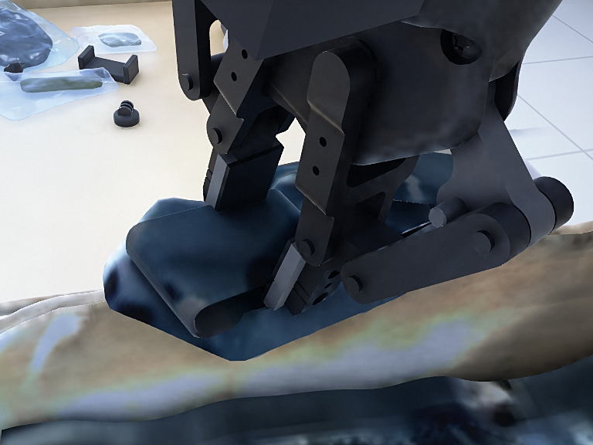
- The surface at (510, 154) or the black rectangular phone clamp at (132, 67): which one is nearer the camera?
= surface at (510, 154)
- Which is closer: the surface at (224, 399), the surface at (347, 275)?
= surface at (347, 275)
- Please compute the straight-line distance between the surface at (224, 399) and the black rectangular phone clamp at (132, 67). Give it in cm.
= 54.3
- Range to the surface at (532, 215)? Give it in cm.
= 14.3
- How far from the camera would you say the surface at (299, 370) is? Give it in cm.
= 35.2
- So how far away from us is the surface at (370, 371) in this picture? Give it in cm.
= 37.2
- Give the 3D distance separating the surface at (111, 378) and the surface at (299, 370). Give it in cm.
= 9.3
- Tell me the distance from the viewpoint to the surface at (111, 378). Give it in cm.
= 31.6
